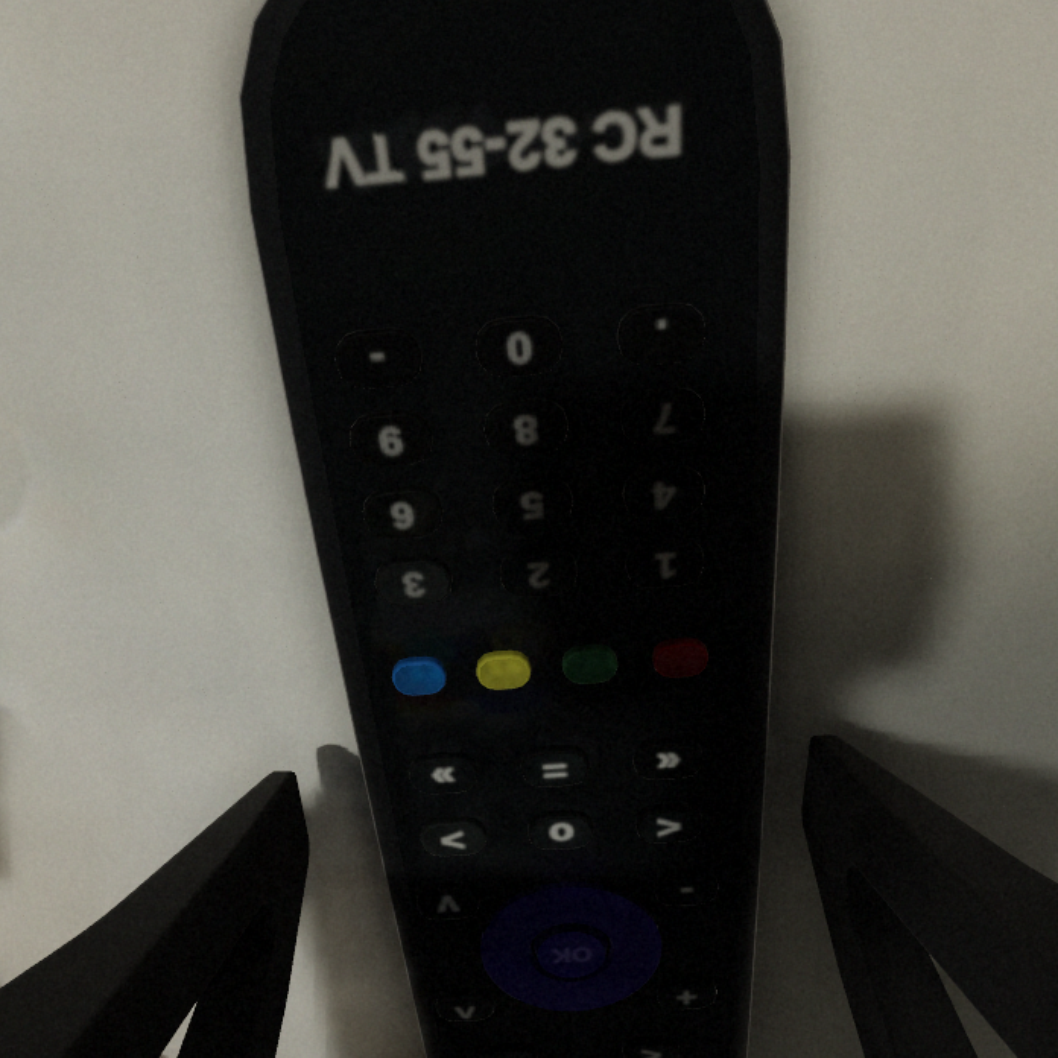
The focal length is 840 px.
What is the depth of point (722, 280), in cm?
7.5
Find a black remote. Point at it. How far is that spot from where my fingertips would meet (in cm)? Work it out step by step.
Where the fingertips would meet: at (550, 790), depth ≈ 10.7 cm
Black remote: at (444, 180), depth ≈ 7.1 cm
Forward = object depth - fingertip depth = 7.1 - 10.7 = -3.6 cm
Right of the fingertips ≈ -1.1 cm
Down from the fingertips ≈ -6.5 cm
Straight-line distance = √(forward² + right² + down²) = √((-3.6)² + (-1.1)² + (-6.5)²) = 7.5 cm
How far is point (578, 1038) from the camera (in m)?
0.12
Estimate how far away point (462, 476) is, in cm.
8.3
